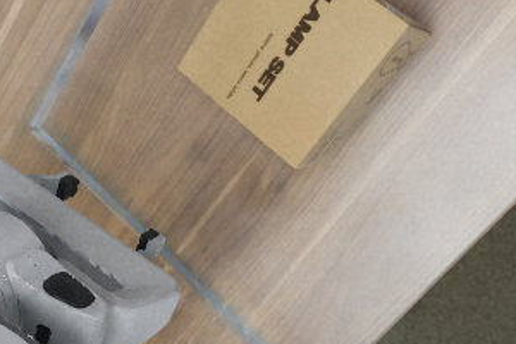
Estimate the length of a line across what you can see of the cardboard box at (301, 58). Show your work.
Physical span ≈ 16.8 cm
Opposite edges: (218, 0), (371, 106)
Span in the image = √((371 - 218)² + (106 - 0)²) = 186 px
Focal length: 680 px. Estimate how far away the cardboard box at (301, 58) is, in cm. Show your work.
Distance = focal length · physical span / span in the image = 680 · 16.8 / 186 = 61.4 cm
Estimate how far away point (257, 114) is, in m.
0.615
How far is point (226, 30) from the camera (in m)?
0.616
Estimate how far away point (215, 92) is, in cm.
63.1
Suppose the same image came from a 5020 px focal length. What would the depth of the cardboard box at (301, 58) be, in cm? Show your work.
Distance = focal length · physical span / span in the image = 5020 · 16.8 / 186 = 453.4 cm
